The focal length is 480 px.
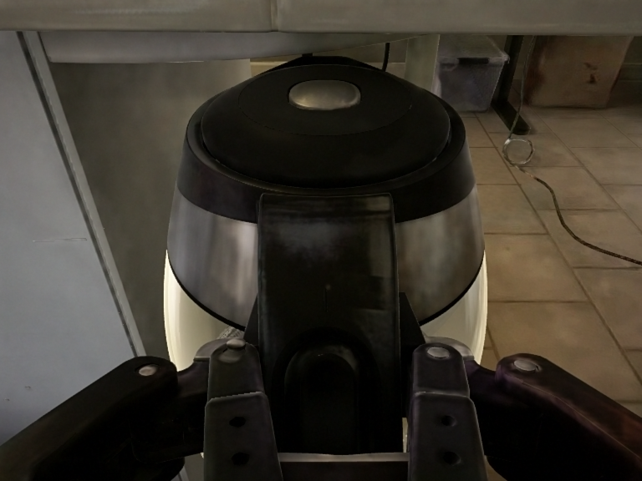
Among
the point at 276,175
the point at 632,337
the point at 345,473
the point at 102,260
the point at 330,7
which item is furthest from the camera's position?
the point at 632,337

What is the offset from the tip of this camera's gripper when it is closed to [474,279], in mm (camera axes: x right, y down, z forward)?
(56, -11, 23)

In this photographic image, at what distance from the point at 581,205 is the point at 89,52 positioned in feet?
5.810

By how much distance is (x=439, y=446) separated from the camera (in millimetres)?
78

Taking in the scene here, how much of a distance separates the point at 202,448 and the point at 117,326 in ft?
0.713

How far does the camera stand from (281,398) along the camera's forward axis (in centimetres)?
11.7

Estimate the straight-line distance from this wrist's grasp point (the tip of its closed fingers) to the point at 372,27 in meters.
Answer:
0.112

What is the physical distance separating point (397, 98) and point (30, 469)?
151 millimetres

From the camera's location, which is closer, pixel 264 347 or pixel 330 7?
pixel 264 347

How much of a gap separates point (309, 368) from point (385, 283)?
32 mm

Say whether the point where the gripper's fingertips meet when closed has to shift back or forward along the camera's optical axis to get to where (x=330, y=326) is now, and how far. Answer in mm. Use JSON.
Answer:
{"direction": "back", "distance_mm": 43}

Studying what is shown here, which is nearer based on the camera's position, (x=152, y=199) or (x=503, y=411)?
(x=503, y=411)

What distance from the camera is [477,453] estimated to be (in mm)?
77

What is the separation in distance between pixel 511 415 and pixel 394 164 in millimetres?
78

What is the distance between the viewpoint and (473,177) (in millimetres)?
182

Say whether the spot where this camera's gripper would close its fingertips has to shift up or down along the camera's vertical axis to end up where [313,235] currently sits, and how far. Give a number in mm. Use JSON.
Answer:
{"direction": "up", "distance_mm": 28}

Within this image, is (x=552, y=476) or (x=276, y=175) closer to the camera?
(x=552, y=476)

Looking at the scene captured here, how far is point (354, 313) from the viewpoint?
12.0 centimetres

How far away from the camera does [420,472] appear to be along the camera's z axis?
0.073 m

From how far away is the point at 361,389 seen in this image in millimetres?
111

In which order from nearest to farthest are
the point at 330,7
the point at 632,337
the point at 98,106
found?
the point at 330,7 → the point at 98,106 → the point at 632,337

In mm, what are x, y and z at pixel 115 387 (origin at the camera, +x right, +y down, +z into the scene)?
(-43, 31, 101)

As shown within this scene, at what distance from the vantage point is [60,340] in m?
0.312

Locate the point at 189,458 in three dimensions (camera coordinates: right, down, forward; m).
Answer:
(-0.116, 0.192, 0.423)

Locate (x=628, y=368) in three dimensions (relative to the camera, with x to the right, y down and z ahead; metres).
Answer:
(0.713, 0.298, 1.117)

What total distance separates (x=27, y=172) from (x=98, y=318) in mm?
103

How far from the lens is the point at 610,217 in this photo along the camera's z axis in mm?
1609
